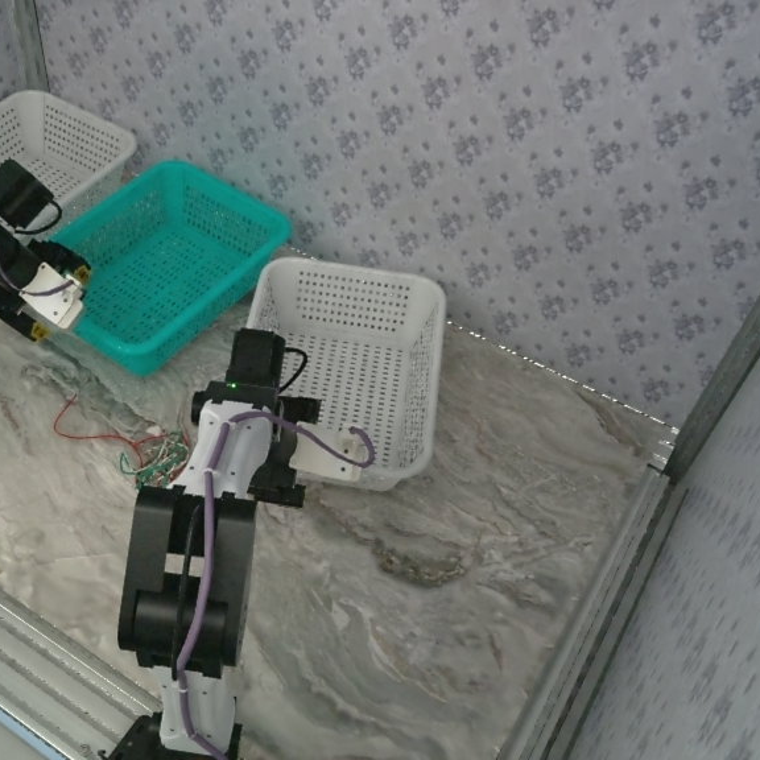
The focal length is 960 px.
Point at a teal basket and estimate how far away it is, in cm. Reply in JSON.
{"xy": [132, 355], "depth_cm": 131.2}
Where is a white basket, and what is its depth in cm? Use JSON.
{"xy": [420, 352], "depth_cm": 135.3}
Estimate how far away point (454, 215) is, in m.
1.351
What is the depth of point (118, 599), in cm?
115.5
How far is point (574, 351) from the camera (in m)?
1.388
